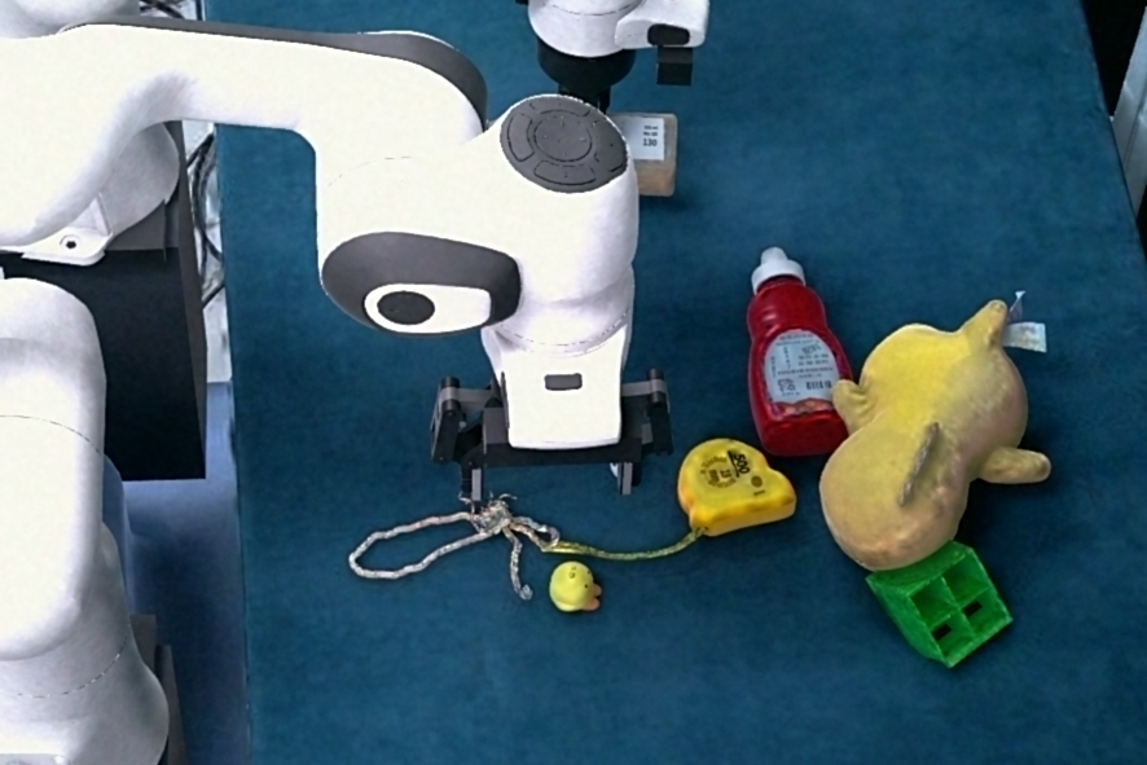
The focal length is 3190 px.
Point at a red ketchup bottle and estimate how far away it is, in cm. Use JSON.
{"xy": [791, 333], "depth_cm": 239.6}
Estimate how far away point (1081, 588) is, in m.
2.324
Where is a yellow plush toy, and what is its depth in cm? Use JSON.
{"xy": [926, 390], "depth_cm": 230.1}
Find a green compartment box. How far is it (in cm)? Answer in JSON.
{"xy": [914, 593], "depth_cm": 226.1}
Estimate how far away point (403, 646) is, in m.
2.293
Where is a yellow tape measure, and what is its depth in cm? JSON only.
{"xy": [726, 487], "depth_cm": 232.9}
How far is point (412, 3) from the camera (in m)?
2.649
